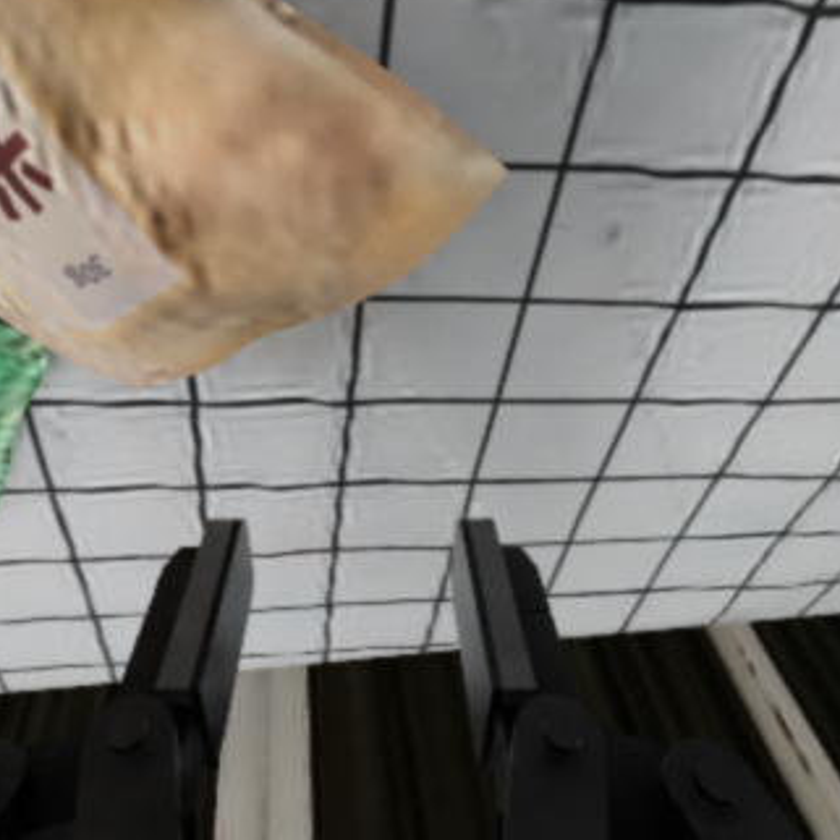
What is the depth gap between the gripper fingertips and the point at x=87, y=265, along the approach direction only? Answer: 2.5 centimetres
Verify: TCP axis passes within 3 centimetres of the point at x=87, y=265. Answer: No
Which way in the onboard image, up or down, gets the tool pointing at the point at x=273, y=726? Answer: Down
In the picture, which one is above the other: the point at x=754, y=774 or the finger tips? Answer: The finger tips
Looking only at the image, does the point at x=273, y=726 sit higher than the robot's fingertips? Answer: No
